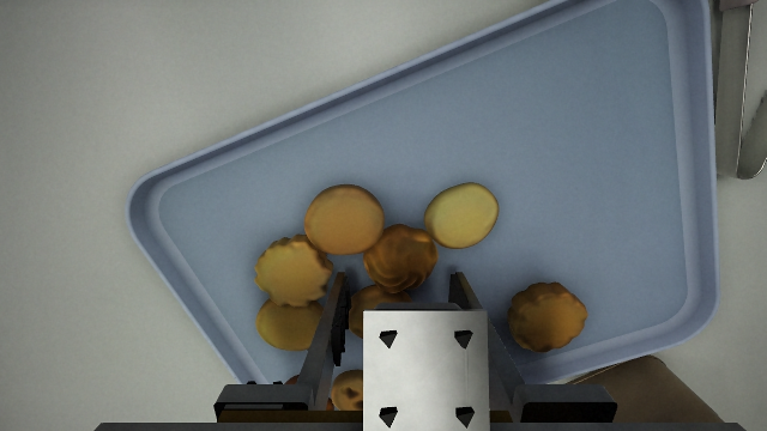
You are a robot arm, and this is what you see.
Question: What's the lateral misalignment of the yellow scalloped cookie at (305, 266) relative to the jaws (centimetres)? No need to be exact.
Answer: 5 centimetres left.

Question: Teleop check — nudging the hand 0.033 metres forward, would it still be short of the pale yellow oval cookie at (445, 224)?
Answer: No.

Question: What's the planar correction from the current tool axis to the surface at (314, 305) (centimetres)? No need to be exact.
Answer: The alignment correction needed for the surface at (314, 305) in gripper coordinates is 5 centimetres left and 2 centimetres down.

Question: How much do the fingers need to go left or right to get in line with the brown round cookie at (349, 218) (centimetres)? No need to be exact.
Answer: 3 centimetres left.

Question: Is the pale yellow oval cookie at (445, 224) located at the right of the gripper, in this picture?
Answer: Yes.

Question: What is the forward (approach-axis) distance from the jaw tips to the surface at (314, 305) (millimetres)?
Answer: 14 millimetres.

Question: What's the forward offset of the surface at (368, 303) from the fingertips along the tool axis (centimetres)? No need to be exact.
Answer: 1 centimetre.

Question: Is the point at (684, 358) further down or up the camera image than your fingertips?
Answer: In the camera image, the point at (684, 358) appears further down.

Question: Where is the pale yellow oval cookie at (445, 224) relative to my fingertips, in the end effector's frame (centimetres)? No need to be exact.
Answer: You'd move 3 centimetres right, 3 centimetres up and 1 centimetre forward.

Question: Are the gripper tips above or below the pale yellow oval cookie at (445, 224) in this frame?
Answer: In the frame, the gripper tips are below the pale yellow oval cookie at (445, 224).

